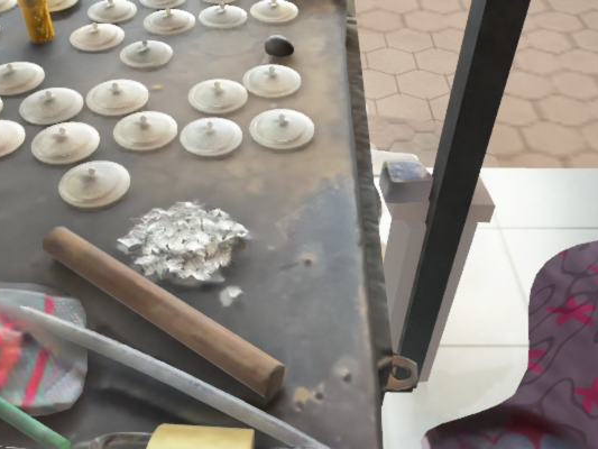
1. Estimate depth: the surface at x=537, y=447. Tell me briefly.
Depth: 21.1 inches.
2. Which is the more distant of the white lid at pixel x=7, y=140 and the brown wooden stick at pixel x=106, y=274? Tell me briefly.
It's the white lid.
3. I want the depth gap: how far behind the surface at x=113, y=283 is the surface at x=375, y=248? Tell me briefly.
2.2 inches more distance.
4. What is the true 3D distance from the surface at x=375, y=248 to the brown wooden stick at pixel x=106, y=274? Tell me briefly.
Roughly 4.3 inches in a straight line.
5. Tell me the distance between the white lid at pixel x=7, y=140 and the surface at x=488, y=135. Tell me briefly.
They're about 22.4 inches apart.
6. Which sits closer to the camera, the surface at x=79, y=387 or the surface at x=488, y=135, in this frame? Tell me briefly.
The surface at x=79, y=387 is closest.
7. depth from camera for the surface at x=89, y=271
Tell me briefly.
The surface at x=89, y=271 sits about 8.4 inches away.
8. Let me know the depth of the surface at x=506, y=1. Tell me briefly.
Looks like 24.3 inches.
